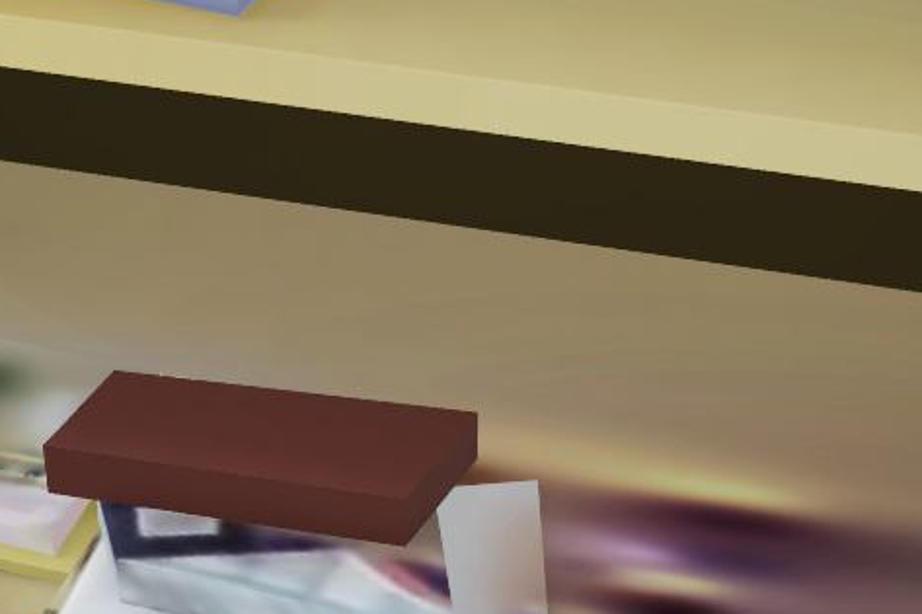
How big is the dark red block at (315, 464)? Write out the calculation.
Physical span ~ 18.9 cm
Edge pixels: (54, 434), (457, 481)
Span in the image = sqrt((457 - 54)**2 + (481 - 434)**2) = 406 px
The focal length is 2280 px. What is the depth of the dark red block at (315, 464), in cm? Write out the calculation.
Distance from the camera = focal length * physical span / span in the image = 2280 * 18.9 / 406 = 106.1 cm
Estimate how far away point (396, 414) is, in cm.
108.4
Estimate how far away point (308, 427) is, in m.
1.073
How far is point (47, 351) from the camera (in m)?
1.195
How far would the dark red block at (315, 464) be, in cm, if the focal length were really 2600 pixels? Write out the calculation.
Distance from the camera = focal length * physical span / span in the image = 2600 * 18.9 / 406 = 121.0 cm
